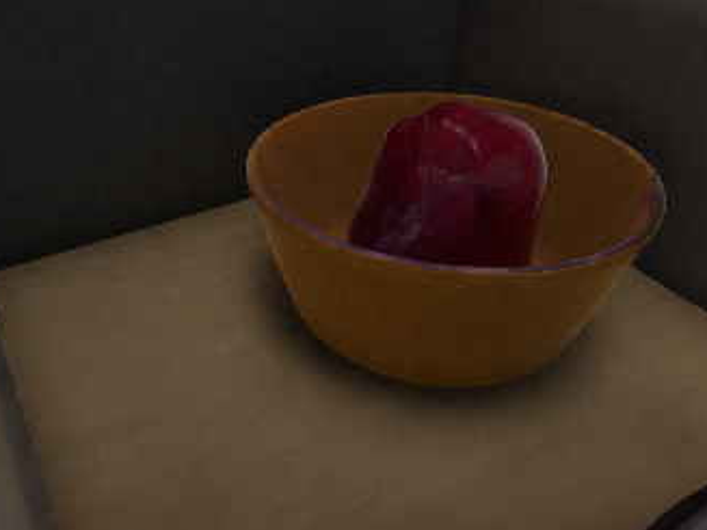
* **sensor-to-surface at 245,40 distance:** 14.1 cm
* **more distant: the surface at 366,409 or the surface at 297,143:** the surface at 297,143
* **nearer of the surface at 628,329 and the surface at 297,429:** the surface at 297,429
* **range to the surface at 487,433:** 10.1 cm
